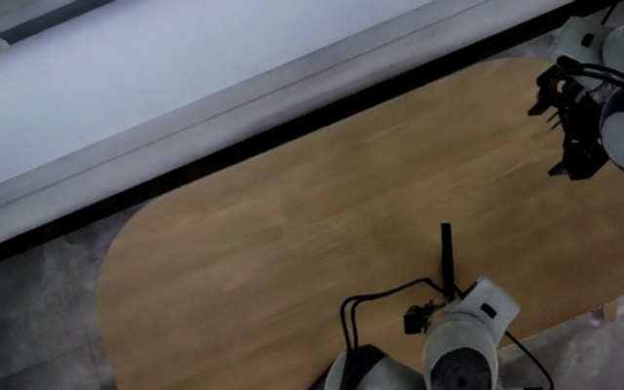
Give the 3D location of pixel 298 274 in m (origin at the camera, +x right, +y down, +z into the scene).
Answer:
(-0.023, 0.140, 1.522)

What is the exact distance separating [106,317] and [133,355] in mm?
87

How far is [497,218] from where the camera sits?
150.4 centimetres

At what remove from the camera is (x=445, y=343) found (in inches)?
38.41

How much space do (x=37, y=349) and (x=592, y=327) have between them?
1251 millimetres

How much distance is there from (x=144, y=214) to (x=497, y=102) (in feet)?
2.227

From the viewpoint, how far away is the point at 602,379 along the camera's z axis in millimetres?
1815

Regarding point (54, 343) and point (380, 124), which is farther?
point (54, 343)

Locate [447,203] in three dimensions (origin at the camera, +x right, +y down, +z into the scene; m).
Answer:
(0.238, 0.015, 1.526)

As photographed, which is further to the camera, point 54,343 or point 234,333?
point 54,343

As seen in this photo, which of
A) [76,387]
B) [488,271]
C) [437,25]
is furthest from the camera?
[76,387]

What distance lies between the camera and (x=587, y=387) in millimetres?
1814

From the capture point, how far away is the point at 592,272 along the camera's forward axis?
145.2 cm

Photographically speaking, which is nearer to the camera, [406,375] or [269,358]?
[406,375]

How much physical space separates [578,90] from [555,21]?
107.9cm

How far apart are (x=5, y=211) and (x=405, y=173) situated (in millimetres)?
879

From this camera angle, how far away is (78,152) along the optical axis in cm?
174.2

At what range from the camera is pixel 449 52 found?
78.49 inches

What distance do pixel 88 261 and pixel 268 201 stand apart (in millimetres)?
683

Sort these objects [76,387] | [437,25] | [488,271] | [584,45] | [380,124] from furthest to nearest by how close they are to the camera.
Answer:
[76,387] > [437,25] > [380,124] > [488,271] > [584,45]

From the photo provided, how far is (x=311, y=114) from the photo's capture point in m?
2.003

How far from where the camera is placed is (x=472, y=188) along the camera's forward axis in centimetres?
152.7

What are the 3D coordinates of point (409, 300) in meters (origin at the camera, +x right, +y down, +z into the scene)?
(0.168, 0.181, 1.480)
